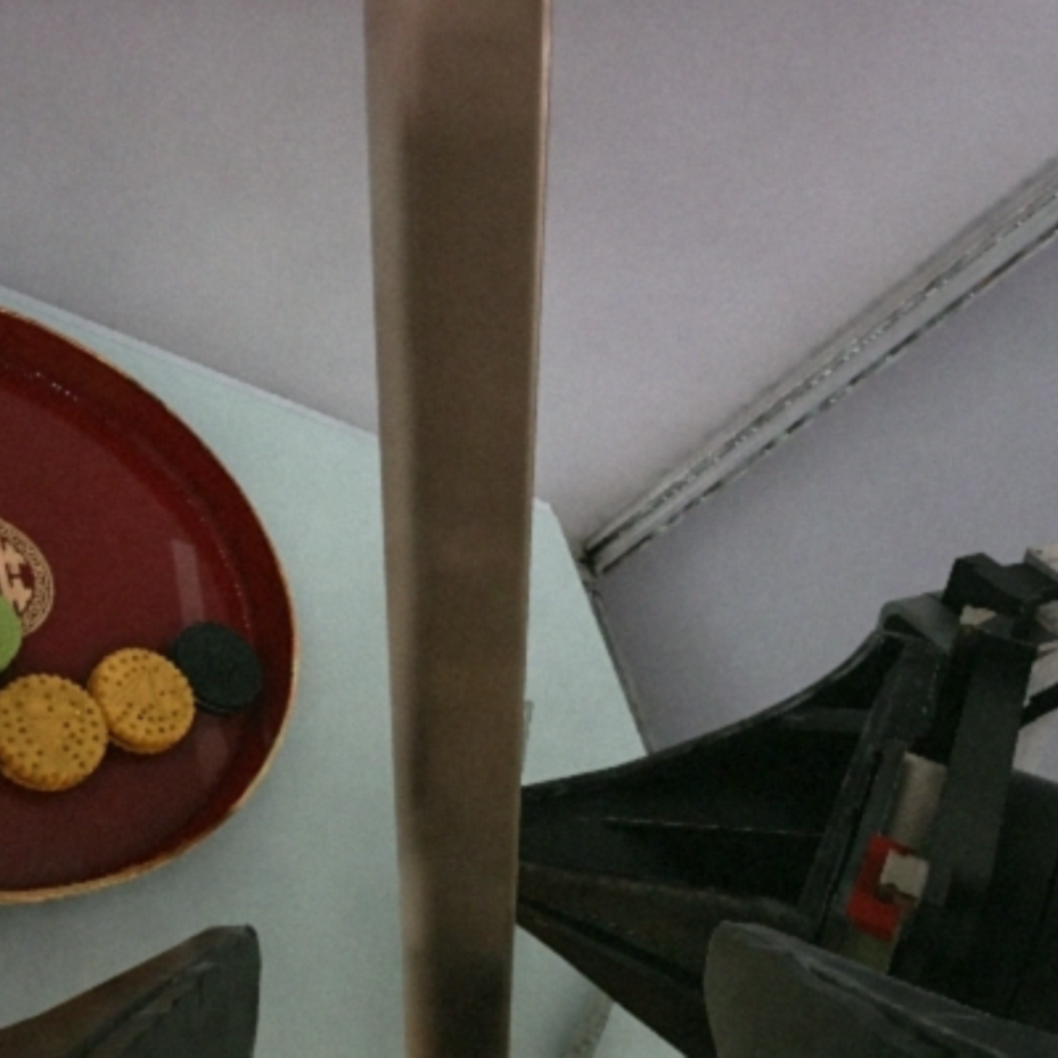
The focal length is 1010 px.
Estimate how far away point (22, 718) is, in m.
0.40
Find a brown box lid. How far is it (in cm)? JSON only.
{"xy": [466, 419], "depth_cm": 7.8}
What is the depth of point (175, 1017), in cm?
7.4
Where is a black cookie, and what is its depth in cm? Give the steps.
Pixel: (204, 665)
Edge pixels: (192, 624), (241, 708)
Size in the image = √((241 - 192)² + (708 - 624)²) = 97 px
Real size ≈ 4.7 cm
Distance from the camera = focal length × real size / size in the image = 1010 × 4.7 / 97 = 48.9 cm
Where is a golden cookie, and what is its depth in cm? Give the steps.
Pixel: (40, 728)
Edge pixels: (2, 690), (87, 774)
Size in the image = √((87 - 2)² + (774 - 690)²) = 120 px
Real size ≈ 4.7 cm
Distance from the camera = focal length × real size / size in the image = 1010 × 4.7 / 120 = 39.6 cm
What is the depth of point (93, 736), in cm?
41.3
